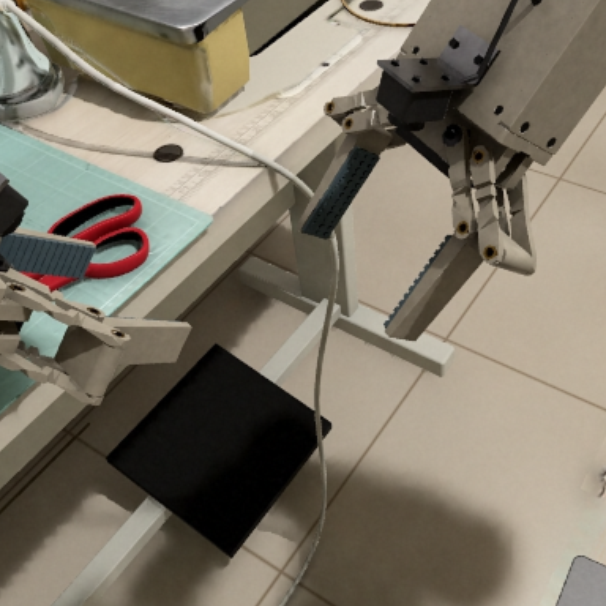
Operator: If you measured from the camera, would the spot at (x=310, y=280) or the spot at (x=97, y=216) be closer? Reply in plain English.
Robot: Between the spot at (x=310, y=280) and the spot at (x=97, y=216), the one more in the foreground is the spot at (x=97, y=216).
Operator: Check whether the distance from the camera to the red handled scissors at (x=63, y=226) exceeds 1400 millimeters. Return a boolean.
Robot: False
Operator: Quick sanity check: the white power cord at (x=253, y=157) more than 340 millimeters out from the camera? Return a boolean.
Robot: True
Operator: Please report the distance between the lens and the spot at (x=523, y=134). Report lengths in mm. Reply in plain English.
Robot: By my estimate, the spot at (x=523, y=134) is 327 millimeters from the camera.
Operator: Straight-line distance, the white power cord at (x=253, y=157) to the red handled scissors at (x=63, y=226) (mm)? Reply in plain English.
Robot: The vector from the white power cord at (x=253, y=157) to the red handled scissors at (x=63, y=226) has a length of 163 millimeters.
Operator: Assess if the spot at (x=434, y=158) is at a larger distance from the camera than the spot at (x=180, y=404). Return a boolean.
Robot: False
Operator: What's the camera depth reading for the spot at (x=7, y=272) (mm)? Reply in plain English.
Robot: In camera coordinates, the spot at (x=7, y=272) has a depth of 326 millimeters.
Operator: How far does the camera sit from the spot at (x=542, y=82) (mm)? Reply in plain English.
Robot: Looking through the camera, the spot at (x=542, y=82) is about 312 millimeters away.
